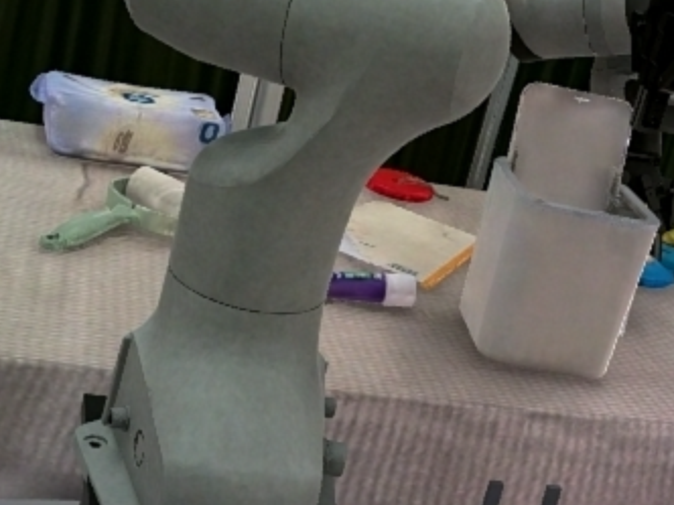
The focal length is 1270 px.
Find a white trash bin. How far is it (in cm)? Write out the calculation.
Position in the image: (557, 305)
Edge pixels: (534, 368), (600, 95)
Apparent size = √((600 - 534)² + (368 - 95)²) = 281 px
Real size ≈ 27.8 cm
Distance = focal length · real size / apparent size = 1270 · 27.8 / 281 = 125.6 cm
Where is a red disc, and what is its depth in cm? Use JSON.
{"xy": [380, 179], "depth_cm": 163.7}
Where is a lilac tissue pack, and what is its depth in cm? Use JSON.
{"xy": [135, 124], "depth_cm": 147.3}
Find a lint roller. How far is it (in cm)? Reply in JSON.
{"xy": [151, 199], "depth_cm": 133.4}
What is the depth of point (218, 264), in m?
0.808
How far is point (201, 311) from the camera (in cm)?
81.6
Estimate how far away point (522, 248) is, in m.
1.152
